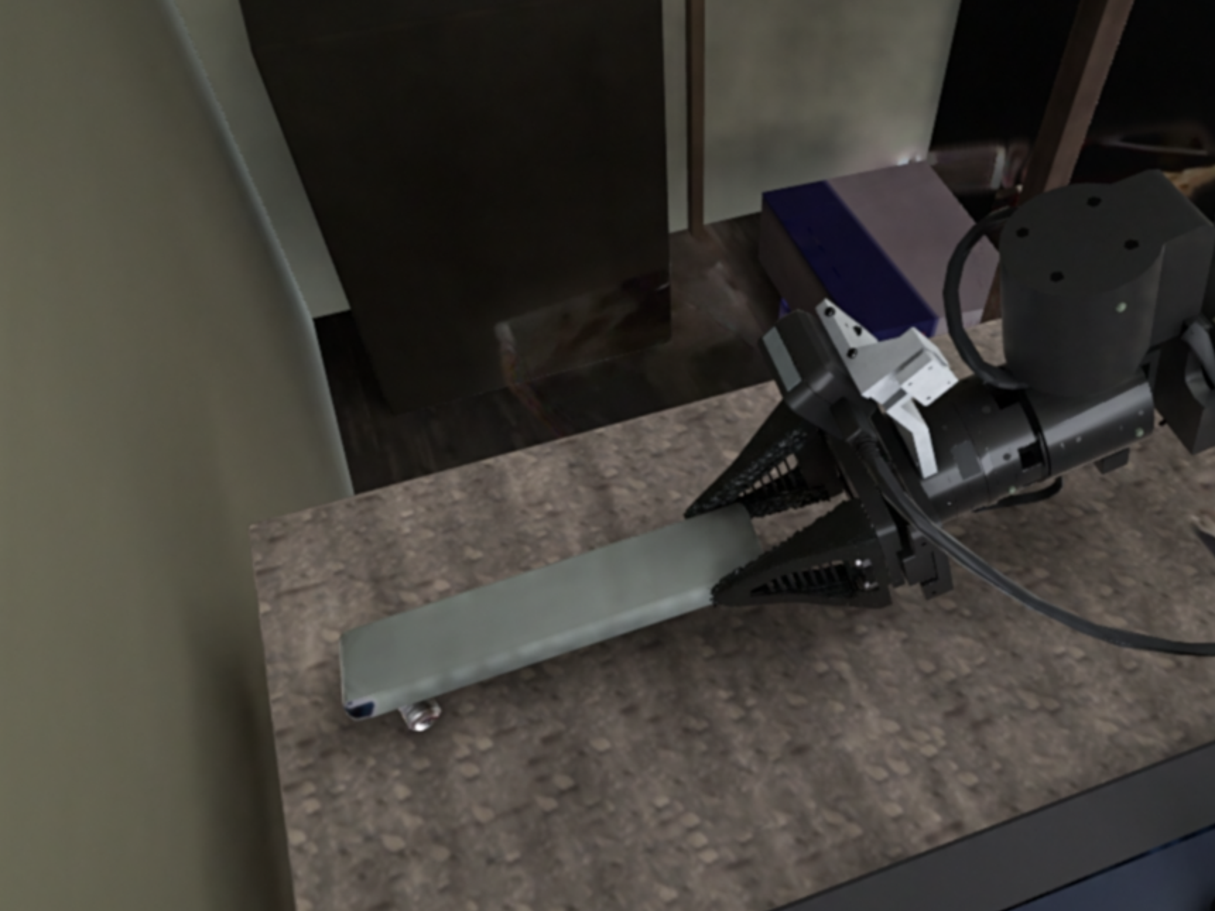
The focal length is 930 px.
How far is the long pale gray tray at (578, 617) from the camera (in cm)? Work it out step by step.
Physical span: about 19.6 cm
Edges: (342, 679), (758, 540)
Apparent span = sqrt((758 - 342)^2 + (679 - 540)^2) = 439 px
Depth = focal length * physical span / apparent span = 930 * 19.6 / 439 = 41.5 cm
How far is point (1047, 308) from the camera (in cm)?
33.7
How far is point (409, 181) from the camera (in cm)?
144.5
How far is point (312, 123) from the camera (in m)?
1.324
